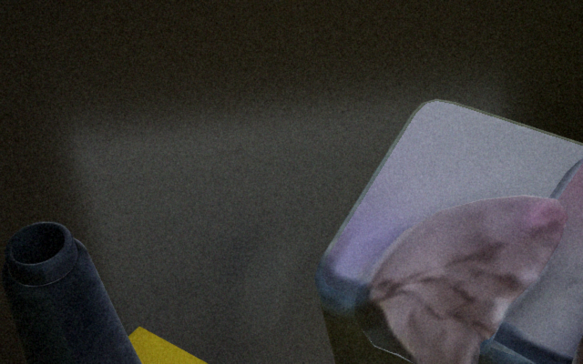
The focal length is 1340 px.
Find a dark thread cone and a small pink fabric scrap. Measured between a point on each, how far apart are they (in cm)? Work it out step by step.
Dark thread cone: at (61, 277), depth ~ 67.6 cm
Small pink fabric scrap: at (439, 262), depth ~ 82.6 cm
Offset in the image plane ~ 20.8 cm
Depth offset = 82.6 - 67.6 = 15.0 cm
Straight-line distance = sqrt(offset in the image plane**2 + depth offset**2) = sqrt(20.8**2 + 15.0**2) = 25.6 cm
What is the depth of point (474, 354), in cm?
79.4
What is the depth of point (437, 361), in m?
0.800
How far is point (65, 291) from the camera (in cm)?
67.5
